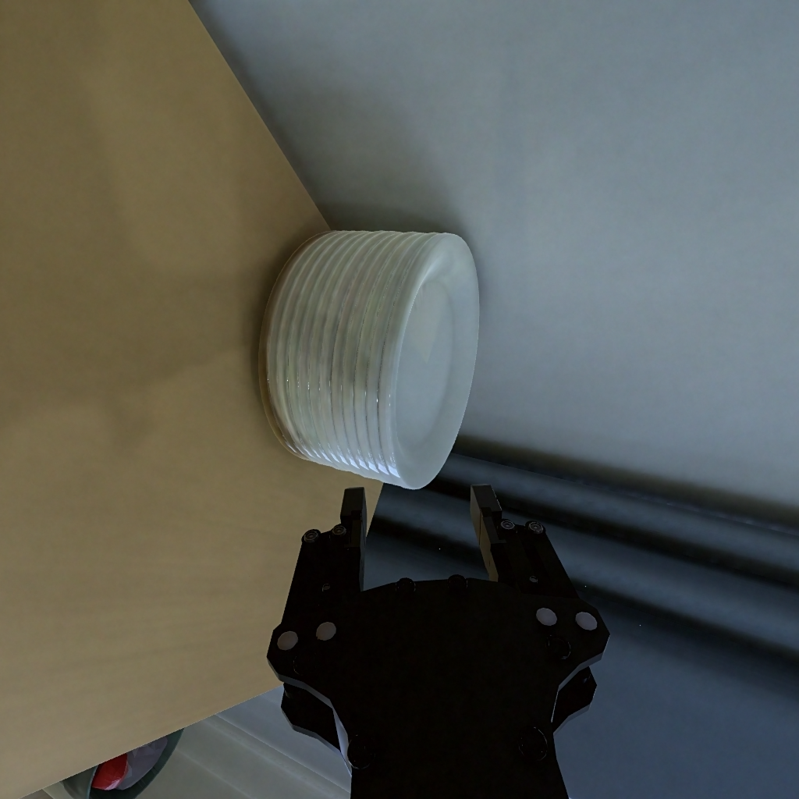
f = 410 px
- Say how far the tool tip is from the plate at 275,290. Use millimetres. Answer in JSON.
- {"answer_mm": 181}
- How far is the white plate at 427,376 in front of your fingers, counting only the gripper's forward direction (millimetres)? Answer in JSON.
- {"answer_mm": 177}
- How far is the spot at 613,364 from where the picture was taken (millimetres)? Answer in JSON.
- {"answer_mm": 453}
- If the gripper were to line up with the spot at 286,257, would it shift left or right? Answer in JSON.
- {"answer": "left"}
